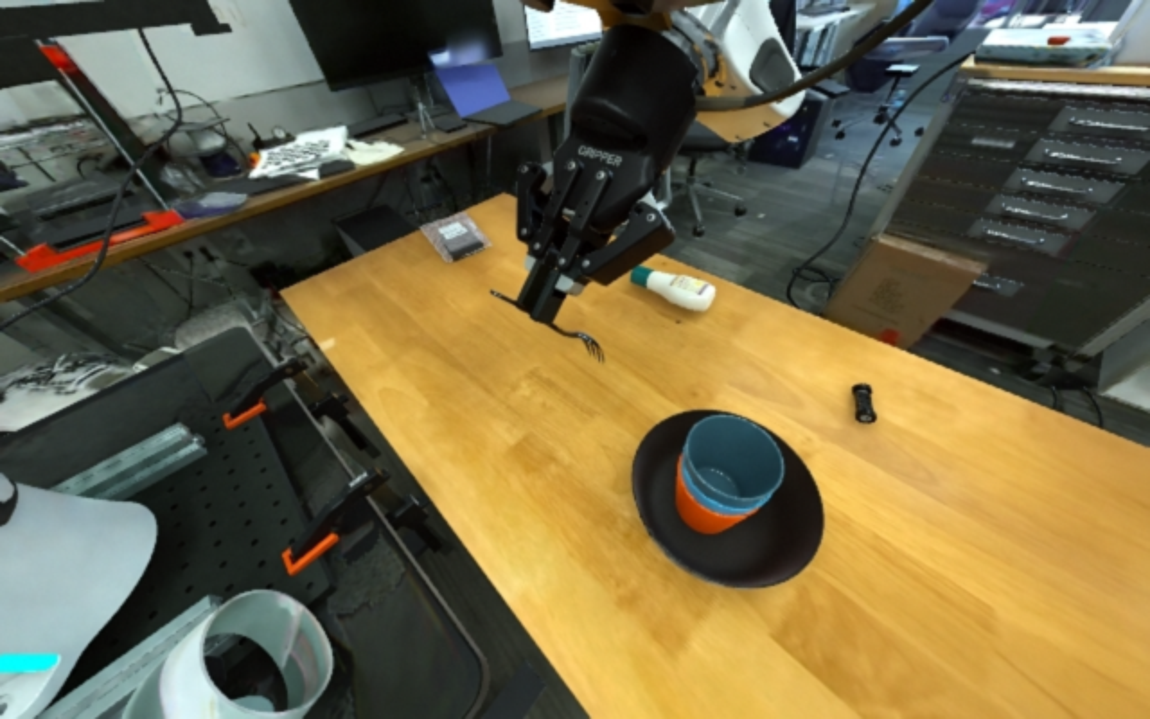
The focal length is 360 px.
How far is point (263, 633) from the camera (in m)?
0.273
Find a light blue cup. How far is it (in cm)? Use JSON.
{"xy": [744, 511], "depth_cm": 28.7}
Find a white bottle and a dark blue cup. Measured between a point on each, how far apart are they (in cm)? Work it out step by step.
White bottle: at (683, 288), depth ≈ 60.1 cm
Dark blue cup: at (741, 468), depth ≈ 34.5 cm
Offset in the image plane ≈ 22.5 cm
Depth offset = 60.1 - 34.5 = 25.6 cm
Total distance = √(offset in the image plane² + depth offset²) = √(22.5² + 25.6²) = 34.1 cm
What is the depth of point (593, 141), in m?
0.235
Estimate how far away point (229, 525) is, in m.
0.343
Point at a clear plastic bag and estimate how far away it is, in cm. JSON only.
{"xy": [464, 236], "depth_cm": 81.5}
